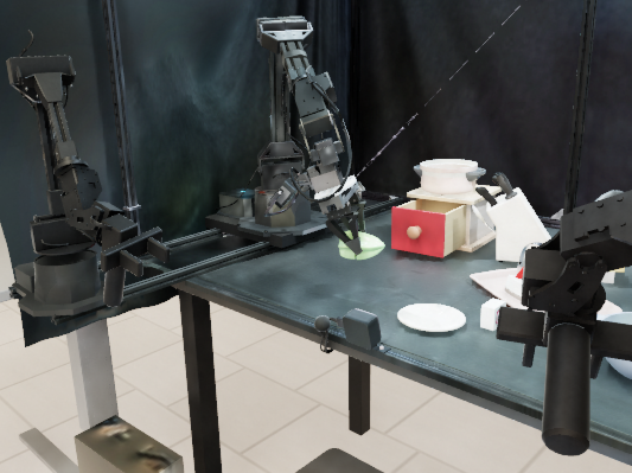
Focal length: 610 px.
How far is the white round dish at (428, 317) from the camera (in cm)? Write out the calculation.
Physical span ≈ 10.1 cm
Opposite edges: (397, 317), (464, 317)
Apparent span = 464 - 397 = 67 px
Depth = focal length * physical span / apparent span = 610 * 10.1 / 67 = 92.0 cm
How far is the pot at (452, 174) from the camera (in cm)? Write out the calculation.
Physical span ≈ 11.7 cm
Opposite edges: (420, 176), (479, 176)
Apparent span = 479 - 420 = 59 px
Depth = focal length * physical span / apparent span = 610 * 11.7 / 59 = 121.0 cm
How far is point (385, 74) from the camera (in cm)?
162.9
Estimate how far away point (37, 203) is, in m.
1.221
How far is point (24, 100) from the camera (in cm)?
118.9
